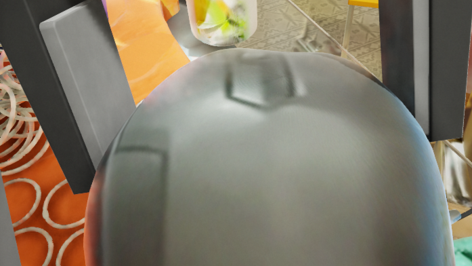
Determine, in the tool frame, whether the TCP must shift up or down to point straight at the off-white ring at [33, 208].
Down
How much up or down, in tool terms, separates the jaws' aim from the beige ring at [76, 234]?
Down: 3.8 inches
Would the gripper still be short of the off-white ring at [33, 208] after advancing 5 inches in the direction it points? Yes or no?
Yes
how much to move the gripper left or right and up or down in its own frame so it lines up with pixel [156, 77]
Left: 3.2 inches, down: 1.1 inches
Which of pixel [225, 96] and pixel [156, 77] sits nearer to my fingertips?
Pixel [225, 96]
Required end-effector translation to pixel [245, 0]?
Left: 0.5 inches, up: 1.1 inches, forward: 14.7 inches
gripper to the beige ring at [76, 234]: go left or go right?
Left
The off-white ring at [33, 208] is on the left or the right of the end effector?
Left
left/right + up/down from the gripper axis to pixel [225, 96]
Left: 0.3 inches, up: 0.6 inches
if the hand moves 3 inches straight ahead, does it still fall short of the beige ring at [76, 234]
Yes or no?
Yes
